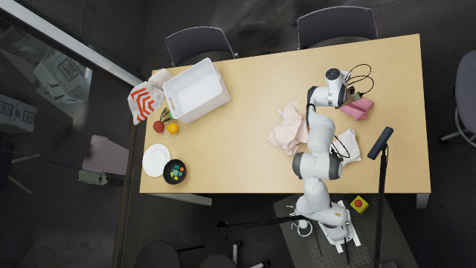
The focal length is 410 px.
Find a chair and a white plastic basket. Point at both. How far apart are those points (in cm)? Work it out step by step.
Chair: pixel (318, 30), depth ~ 257.4 cm
White plastic basket: pixel (201, 89), depth ~ 282.1 cm
Offset across the image ~ 83.4 cm
Depth offset = 282.1 - 257.4 = 24.7 cm
Distance = sqrt(offset across the image**2 + depth offset**2) = sqrt(83.4**2 + 24.7**2) = 87.0 cm
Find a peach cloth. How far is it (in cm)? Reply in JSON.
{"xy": [283, 131], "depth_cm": 240.6}
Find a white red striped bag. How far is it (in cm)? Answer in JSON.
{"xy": [140, 95], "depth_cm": 284.8}
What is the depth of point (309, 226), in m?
2.38
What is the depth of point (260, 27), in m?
3.96
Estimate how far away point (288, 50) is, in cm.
377.6
